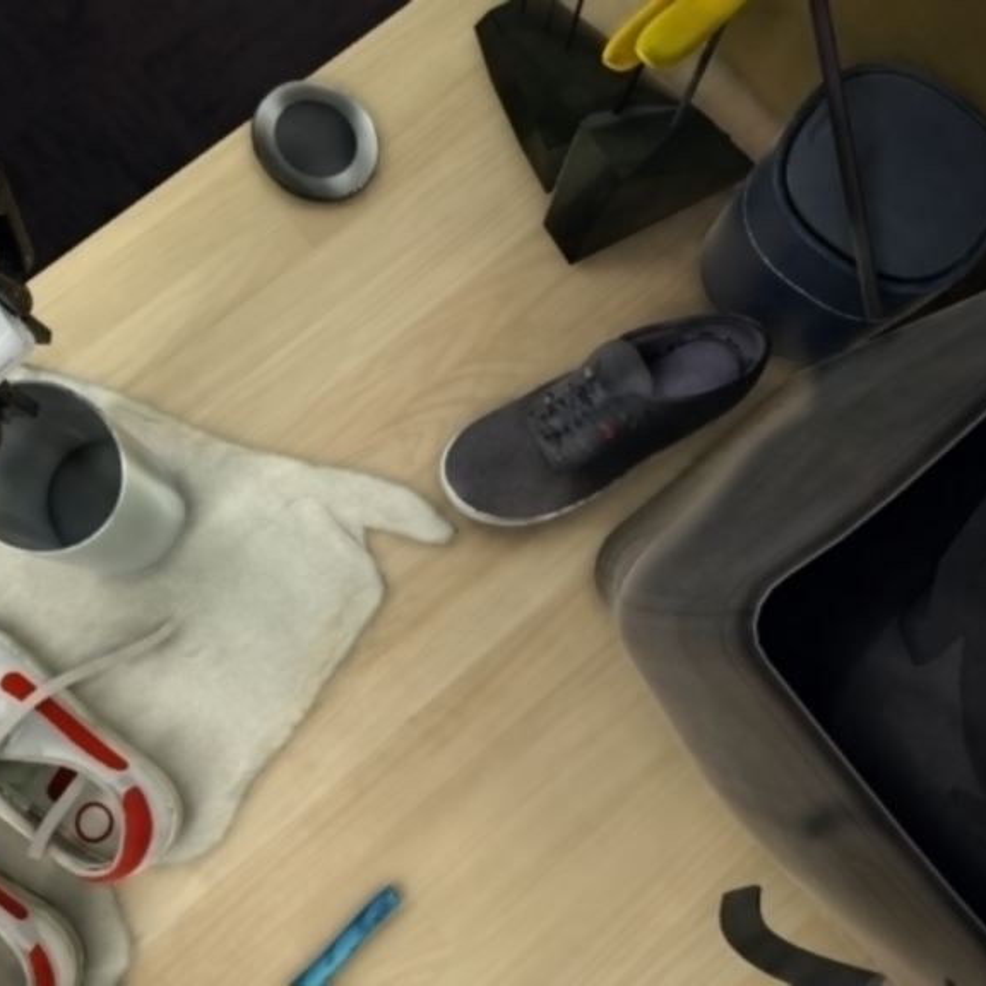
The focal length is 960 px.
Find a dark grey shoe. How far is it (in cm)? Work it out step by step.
Position in the image: (635, 392)
Endpoints: (455, 504), (761, 324)
Size in the image = sqrt((761 - 455)^2 + (504 - 324)^2) = 355 px
Physical size ≈ 22.2 cm
Distance = focal length * physical size / size in the image = 960 * 22.2 / 355 = 60.0 cm
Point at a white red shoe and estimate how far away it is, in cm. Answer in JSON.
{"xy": [76, 795], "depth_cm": 55.5}
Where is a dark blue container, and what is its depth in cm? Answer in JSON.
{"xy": [810, 329], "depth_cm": 61.2}
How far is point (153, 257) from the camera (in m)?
0.674
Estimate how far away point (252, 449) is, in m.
0.651
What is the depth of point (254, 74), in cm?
163.5
